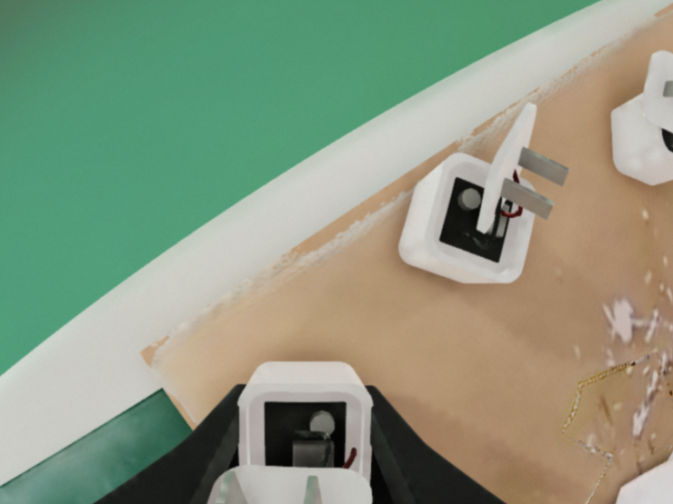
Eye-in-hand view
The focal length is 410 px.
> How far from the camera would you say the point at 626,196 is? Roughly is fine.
Around 15 cm.
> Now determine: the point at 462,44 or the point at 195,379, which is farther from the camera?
The point at 462,44.
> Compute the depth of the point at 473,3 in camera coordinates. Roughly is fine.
Around 16 cm.
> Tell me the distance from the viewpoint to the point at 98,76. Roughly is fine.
Around 15 cm.
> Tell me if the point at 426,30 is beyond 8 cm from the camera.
Yes.
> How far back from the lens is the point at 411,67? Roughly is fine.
Around 16 cm.
